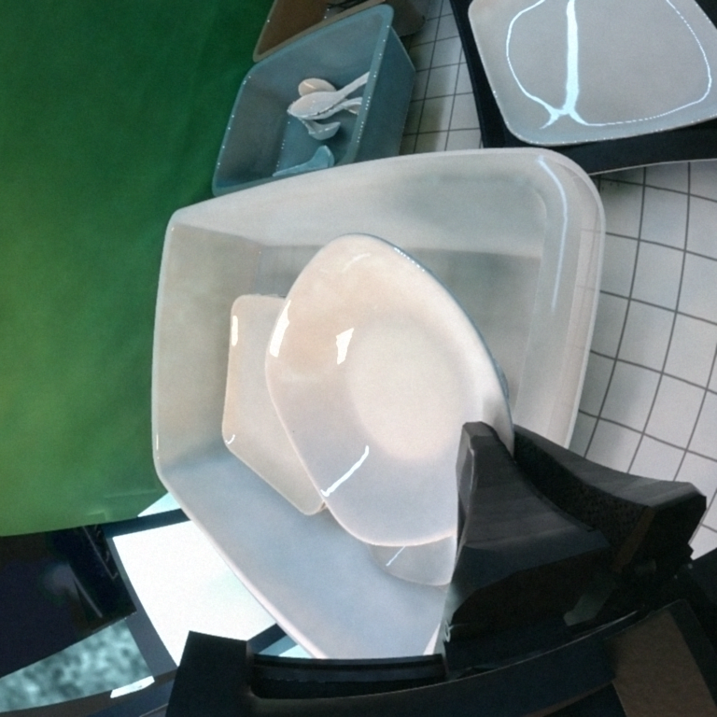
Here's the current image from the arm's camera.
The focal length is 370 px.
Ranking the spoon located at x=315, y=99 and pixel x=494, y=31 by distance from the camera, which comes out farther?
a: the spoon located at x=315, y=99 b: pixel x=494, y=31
a

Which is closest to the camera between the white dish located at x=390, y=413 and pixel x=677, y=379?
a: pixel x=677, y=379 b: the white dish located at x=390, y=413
b

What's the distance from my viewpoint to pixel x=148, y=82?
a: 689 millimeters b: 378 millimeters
b

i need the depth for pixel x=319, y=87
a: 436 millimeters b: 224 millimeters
a

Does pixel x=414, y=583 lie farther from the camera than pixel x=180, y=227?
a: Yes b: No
b

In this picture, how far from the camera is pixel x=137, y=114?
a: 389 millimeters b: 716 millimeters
a

